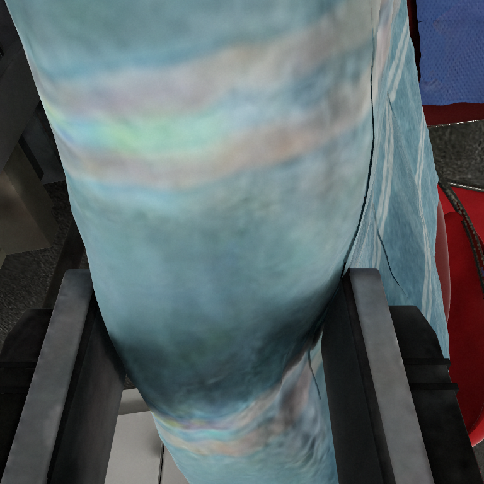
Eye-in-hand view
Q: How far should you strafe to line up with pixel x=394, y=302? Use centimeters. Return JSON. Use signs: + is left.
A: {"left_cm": -5.8}
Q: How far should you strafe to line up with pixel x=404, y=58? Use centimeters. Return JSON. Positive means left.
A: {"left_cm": -9.0}
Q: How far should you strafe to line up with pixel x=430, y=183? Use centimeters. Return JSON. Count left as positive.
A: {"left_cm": -11.9}
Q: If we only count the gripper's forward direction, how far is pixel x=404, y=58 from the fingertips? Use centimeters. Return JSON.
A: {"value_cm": 22.7}
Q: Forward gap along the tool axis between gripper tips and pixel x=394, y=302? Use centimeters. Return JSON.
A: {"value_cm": 7.5}
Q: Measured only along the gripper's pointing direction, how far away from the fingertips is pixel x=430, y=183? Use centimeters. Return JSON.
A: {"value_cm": 21.8}
